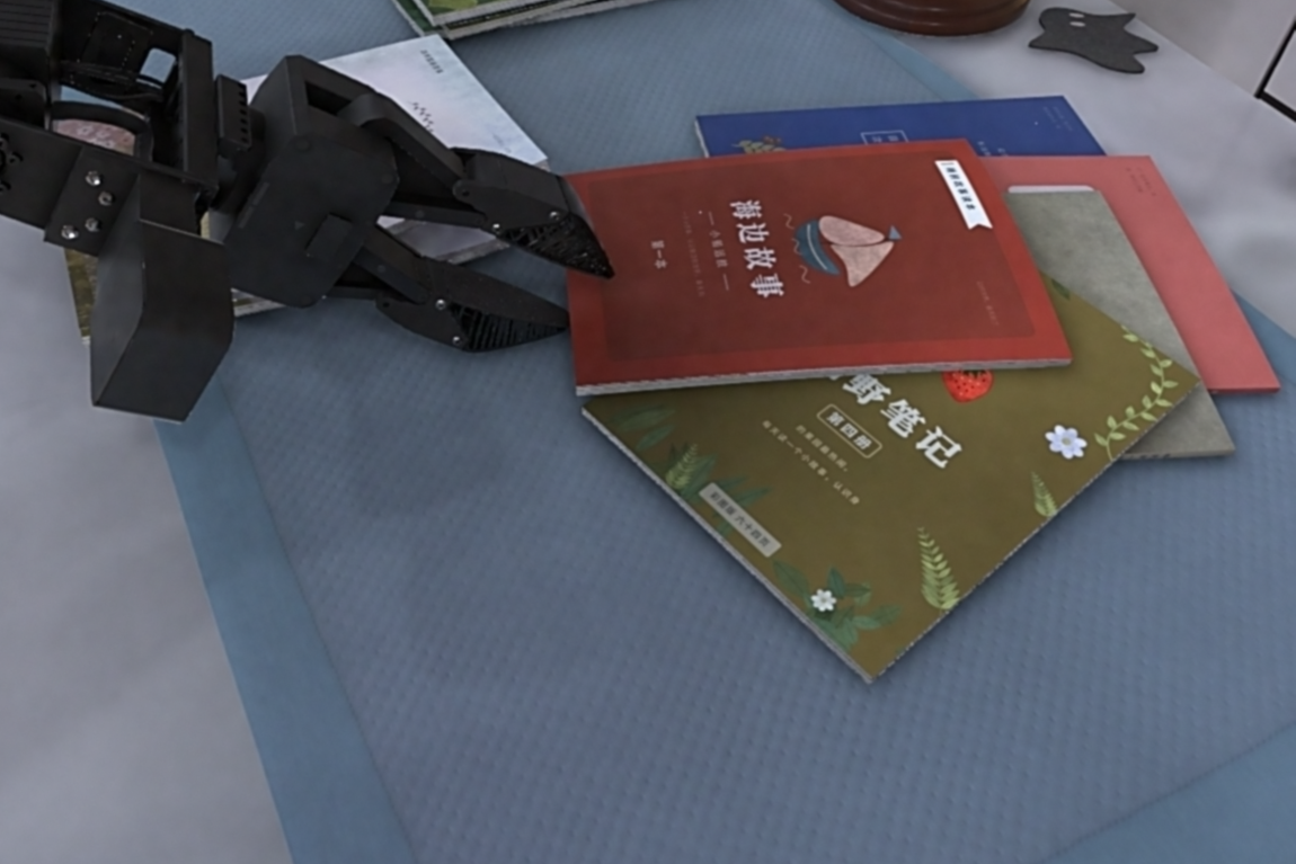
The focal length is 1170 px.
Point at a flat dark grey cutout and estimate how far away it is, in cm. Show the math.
Location: (1110, 43)
Edge pixels: (1039, 18), (1157, 51)
Apparent size = √((1157 − 1039)² + (51 − 18)²) = 123 px
Physical size ≈ 7.6 cm
Distance = focal length × physical size / apparent size = 1170 × 7.6 / 123 = 72.3 cm
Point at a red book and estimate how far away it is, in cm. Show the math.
Location: (844, 235)
Edge pixels: (566, 279), (1028, 251)
Apparent size = √((1028 − 566)² + (279 − 251)²) = 463 px
Physical size ≈ 22.0 cm
Distance = focal length × physical size / apparent size = 1170 × 22.0 / 463 = 55.6 cm
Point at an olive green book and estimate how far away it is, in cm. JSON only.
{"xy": [811, 478], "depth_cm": 48.4}
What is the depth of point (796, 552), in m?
0.462
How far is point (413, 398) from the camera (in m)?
0.527
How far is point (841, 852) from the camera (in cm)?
39.2
